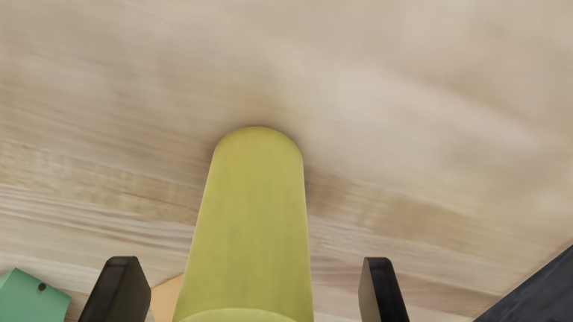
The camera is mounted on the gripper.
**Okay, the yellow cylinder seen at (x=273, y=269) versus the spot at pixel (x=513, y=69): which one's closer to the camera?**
yellow cylinder seen at (x=273, y=269)

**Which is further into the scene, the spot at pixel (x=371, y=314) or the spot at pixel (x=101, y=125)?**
spot at pixel (x=101, y=125)

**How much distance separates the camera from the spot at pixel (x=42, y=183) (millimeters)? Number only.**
161

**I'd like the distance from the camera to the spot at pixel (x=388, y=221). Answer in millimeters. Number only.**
176

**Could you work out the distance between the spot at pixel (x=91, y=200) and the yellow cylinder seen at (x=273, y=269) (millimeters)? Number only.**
114

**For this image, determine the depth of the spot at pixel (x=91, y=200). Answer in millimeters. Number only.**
167

